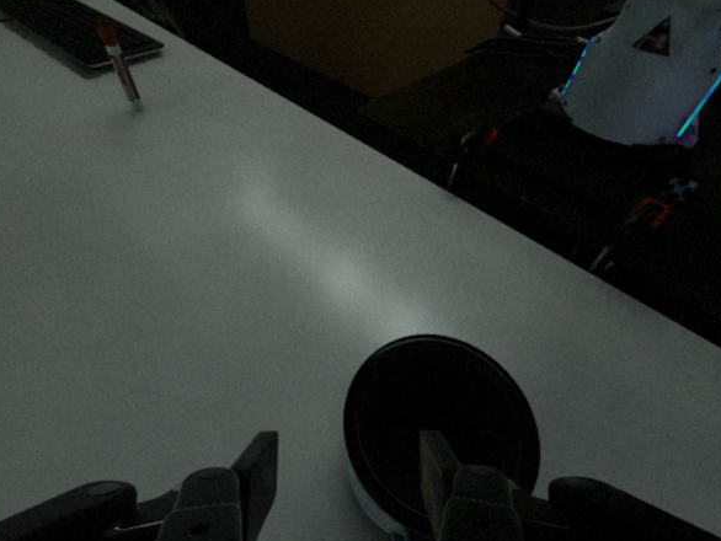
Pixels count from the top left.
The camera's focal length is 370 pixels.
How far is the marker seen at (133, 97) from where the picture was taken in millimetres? Approximately 543 mm.
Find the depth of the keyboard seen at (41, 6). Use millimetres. Roughly 767 mm from the viewpoint.
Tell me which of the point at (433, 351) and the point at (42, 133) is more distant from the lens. The point at (42, 133) is farther.
